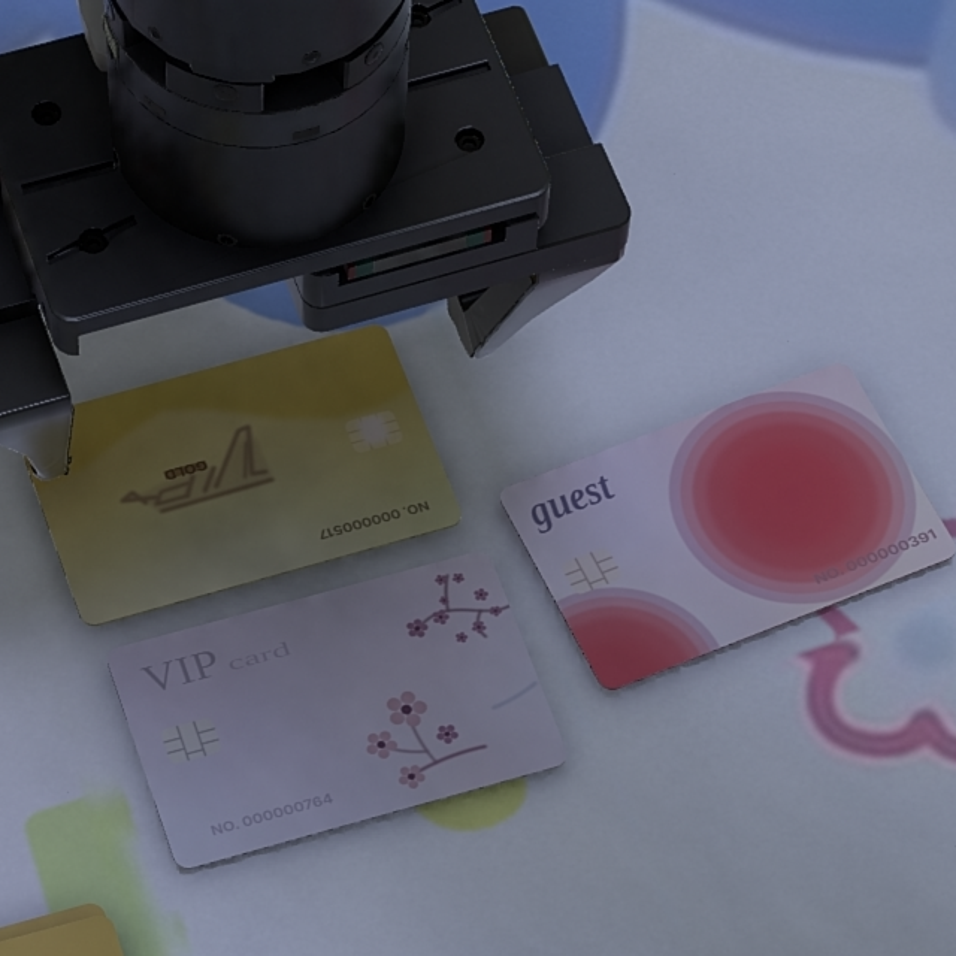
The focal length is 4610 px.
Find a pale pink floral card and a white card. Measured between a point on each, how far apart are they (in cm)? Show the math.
Pale pink floral card: at (312, 711), depth ≈ 96.9 cm
White card: at (771, 551), depth ≈ 99.4 cm
Difference in the image plane ≈ 10.4 cm
Depth difference = 99.4 - 96.9 = 2.5 cm
Straight-line distance = √(difference in the image plane² + depth difference²) = √(10.4² + 2.5²) = 10.7 cm
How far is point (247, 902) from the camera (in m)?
0.947
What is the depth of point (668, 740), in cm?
97.1
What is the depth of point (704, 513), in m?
0.998
